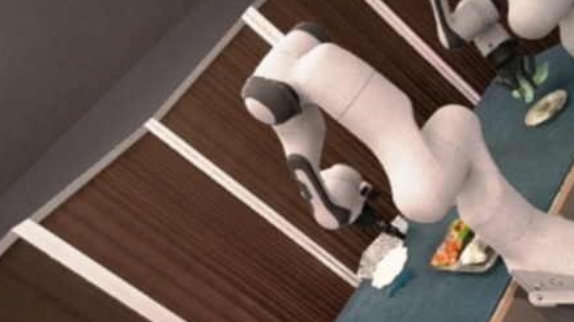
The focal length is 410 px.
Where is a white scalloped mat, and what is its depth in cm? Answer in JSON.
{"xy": [384, 269], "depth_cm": 144.7}
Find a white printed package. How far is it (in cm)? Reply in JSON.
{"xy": [472, 256], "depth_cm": 101.6}
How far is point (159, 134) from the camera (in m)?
1.709
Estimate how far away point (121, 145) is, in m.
1.597
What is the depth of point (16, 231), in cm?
125.8
